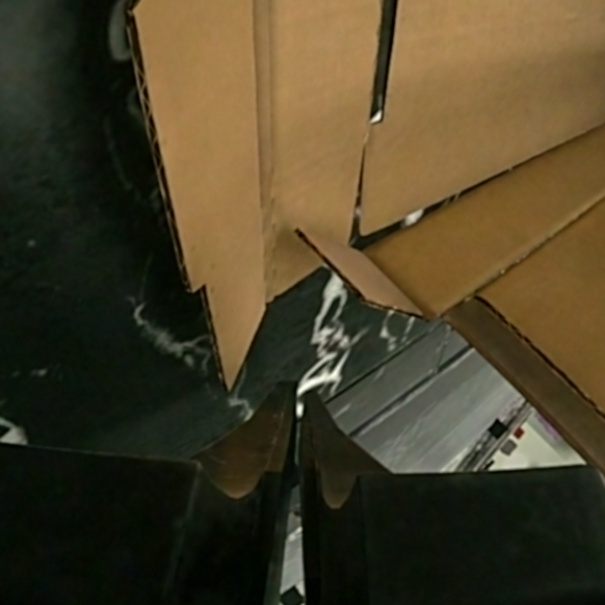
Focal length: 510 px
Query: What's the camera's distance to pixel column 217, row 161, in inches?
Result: Pixel column 217, row 161 appears at a camera distance of 3.0 inches.
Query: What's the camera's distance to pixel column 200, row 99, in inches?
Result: Pixel column 200, row 99 appears at a camera distance of 2.6 inches.
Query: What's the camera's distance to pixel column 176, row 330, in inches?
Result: Pixel column 176, row 330 appears at a camera distance of 4.8 inches.
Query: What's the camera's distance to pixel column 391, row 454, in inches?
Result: Pixel column 391, row 454 appears at a camera distance of 15.2 inches.
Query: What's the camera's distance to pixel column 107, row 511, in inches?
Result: Pixel column 107, row 511 appears at a camera distance of 1.2 inches.
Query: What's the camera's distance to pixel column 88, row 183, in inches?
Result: Pixel column 88, row 183 appears at a camera distance of 3.2 inches.
